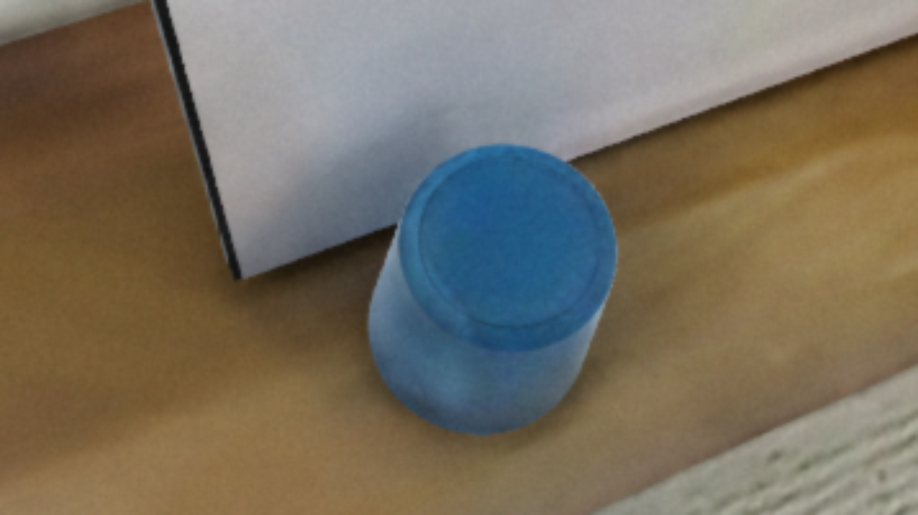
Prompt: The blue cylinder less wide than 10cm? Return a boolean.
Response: true

